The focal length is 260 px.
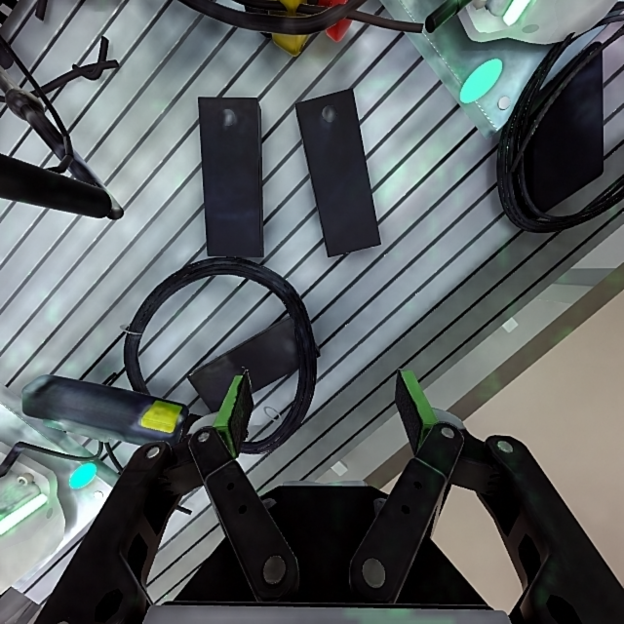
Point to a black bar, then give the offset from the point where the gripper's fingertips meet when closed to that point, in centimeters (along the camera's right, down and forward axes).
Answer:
(332, 123), offset (1.4, -22.5, 9.2)

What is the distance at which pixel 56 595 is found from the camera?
0.066 meters

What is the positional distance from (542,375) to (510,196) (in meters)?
0.191

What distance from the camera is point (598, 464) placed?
17.4cm

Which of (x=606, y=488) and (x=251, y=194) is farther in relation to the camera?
(x=251, y=194)

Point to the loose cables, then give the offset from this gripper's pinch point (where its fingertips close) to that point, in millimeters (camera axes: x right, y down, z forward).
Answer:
[586,61], offset (212, -238, 43)

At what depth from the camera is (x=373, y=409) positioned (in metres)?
0.335

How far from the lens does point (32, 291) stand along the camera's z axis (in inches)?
12.09

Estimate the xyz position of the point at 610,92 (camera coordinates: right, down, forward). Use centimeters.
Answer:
(31.0, -22.8, 26.8)

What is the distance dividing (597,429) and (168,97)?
1.515ft

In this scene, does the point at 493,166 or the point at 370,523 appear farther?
the point at 493,166

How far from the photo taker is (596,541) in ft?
0.602

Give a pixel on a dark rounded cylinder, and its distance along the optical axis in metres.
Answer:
(157, 422), 0.275 metres

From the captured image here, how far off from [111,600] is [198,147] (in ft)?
1.102

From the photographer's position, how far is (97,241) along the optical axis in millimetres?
298

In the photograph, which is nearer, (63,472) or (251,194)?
(251,194)

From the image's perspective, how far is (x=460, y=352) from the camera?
1.051ft

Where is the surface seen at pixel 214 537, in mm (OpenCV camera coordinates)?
(-141, 324, 372)

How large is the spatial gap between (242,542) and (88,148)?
0.387 m

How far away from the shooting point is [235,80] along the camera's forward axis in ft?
0.879
